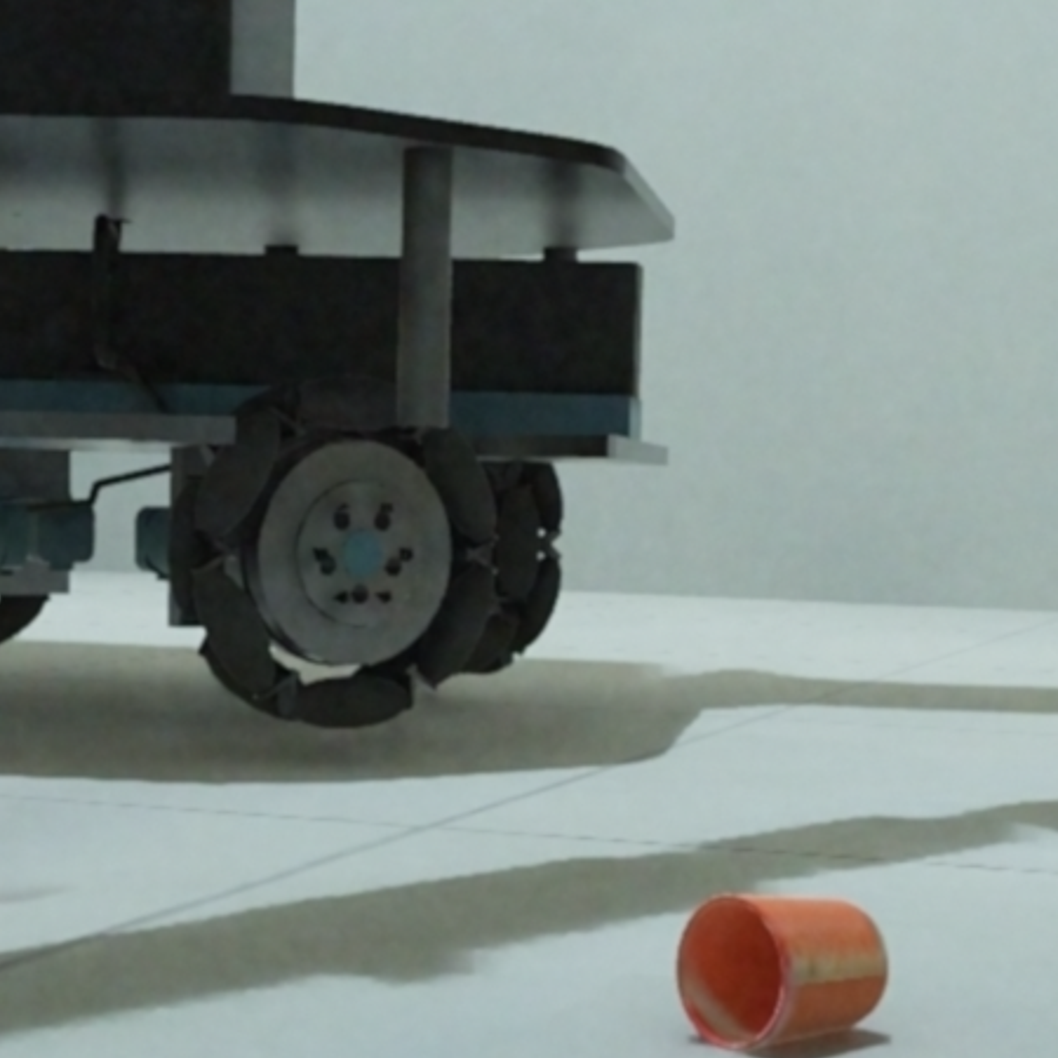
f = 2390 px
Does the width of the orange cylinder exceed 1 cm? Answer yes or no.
yes
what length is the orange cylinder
4.6 cm
